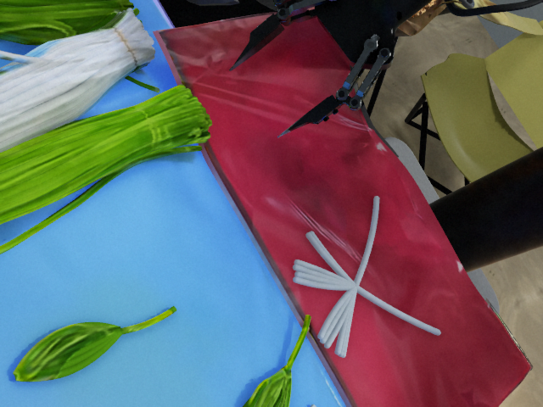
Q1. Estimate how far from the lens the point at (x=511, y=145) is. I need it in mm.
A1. Around 1460 mm

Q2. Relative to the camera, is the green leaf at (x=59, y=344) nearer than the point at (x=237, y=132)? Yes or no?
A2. Yes

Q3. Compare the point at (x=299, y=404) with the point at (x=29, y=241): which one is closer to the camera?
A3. The point at (x=29, y=241)

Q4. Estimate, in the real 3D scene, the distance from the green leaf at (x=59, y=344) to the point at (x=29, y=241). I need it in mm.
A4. Around 88 mm

